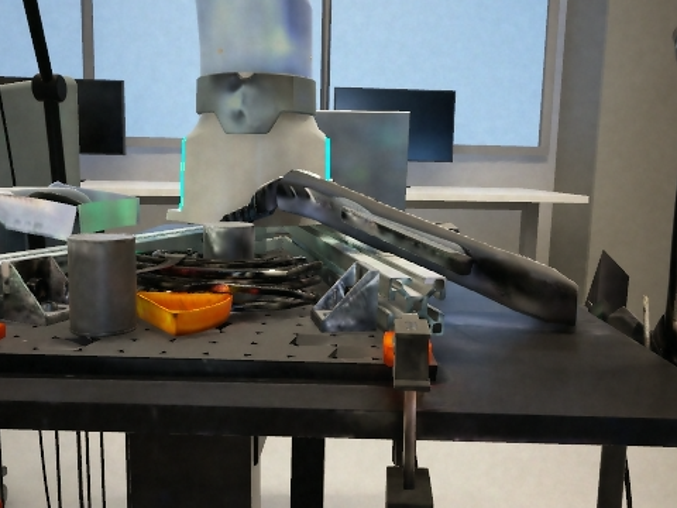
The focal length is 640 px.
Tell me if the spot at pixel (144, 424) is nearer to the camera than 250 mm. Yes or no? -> No
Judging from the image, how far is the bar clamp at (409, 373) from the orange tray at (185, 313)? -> ~173 mm
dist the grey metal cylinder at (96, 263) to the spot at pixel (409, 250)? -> ~238 mm
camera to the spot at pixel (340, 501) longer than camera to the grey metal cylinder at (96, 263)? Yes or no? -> Yes
